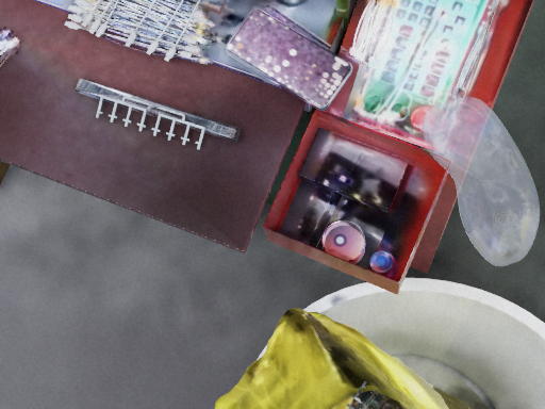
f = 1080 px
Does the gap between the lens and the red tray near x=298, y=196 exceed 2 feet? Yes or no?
Yes
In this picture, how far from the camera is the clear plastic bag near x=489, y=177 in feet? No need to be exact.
5
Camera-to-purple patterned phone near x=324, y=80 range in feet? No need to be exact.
5
